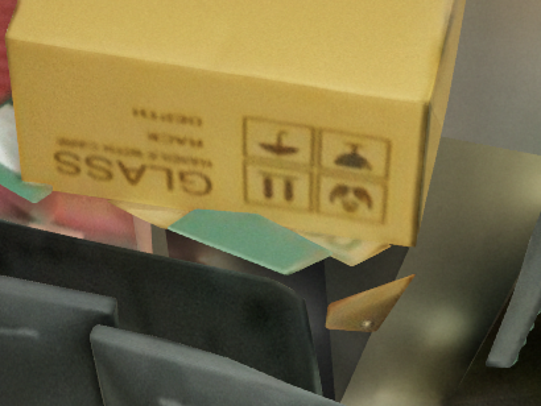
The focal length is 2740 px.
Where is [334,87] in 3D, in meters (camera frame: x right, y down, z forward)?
(0.051, -0.093, 2.204)

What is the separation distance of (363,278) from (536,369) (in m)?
0.181

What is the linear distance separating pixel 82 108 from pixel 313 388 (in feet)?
1.053

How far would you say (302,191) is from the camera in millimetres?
2279

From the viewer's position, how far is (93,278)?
7.620ft

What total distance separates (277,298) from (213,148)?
13.8 cm

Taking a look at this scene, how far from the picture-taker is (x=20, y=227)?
2307 mm

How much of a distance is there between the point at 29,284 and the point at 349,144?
289 mm

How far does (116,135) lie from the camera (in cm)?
228.5

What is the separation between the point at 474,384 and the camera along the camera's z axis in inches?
98.95

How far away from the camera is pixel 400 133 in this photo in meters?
2.218

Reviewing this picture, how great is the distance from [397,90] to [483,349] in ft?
1.310

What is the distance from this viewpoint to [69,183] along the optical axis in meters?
2.338

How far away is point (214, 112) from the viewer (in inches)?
88.39

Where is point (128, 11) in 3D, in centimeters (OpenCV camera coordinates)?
(-11.7, -15.8, 225.3)

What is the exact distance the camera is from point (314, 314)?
8.018 feet

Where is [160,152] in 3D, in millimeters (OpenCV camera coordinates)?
(-92, -42, 2288)
